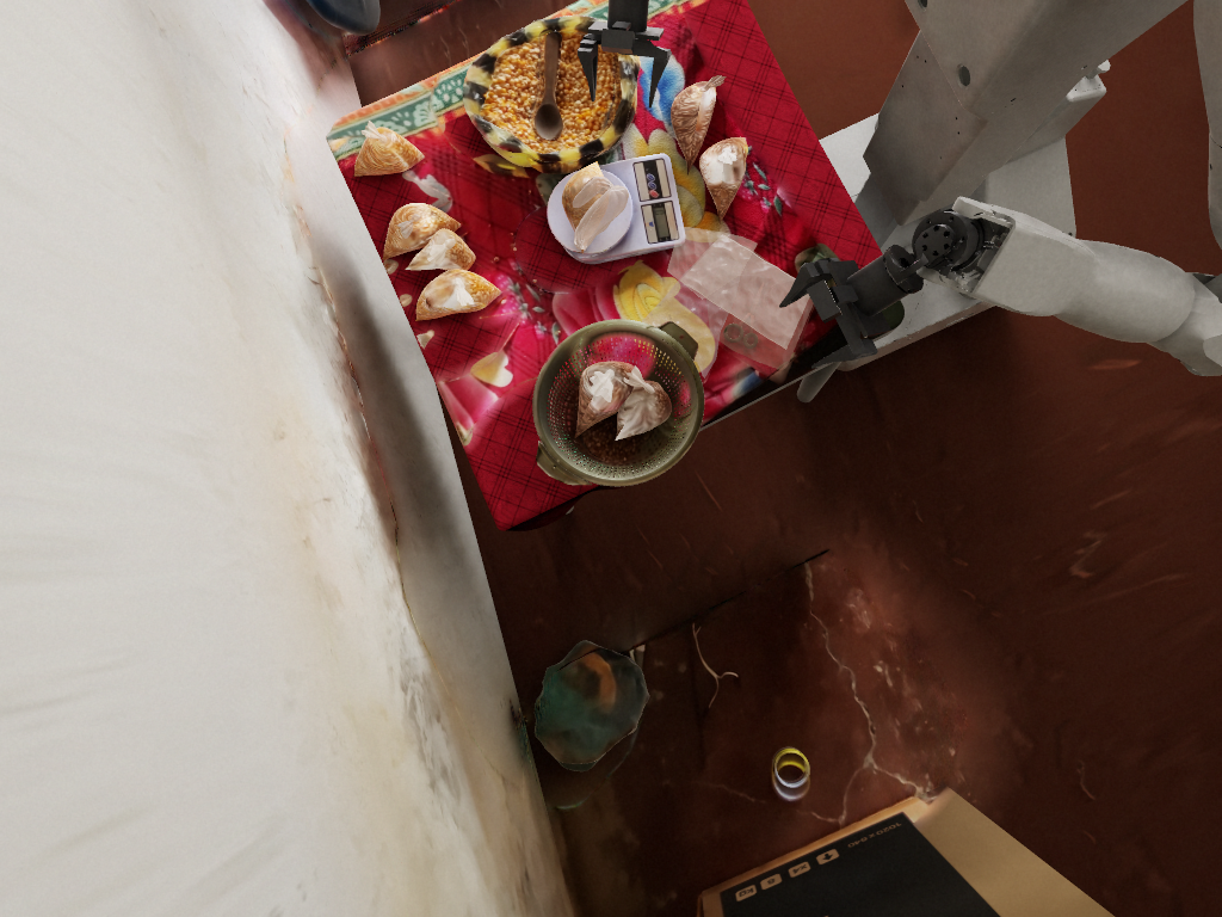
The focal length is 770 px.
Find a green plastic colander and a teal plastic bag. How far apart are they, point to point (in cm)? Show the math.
Green plastic colander: at (634, 451), depth ≈ 124.7 cm
Teal plastic bag: at (575, 718), depth ≈ 178.4 cm
Gap across the image ≈ 62.5 cm
Depth gap = 178.4 - 124.7 = 53.7 cm
Straight-line distance = √(gap across the image² + depth gap²) = √(62.5² + 53.7²) = 82.4 cm
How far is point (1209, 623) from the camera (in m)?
1.84
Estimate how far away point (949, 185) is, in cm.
131.2
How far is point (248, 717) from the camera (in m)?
0.81
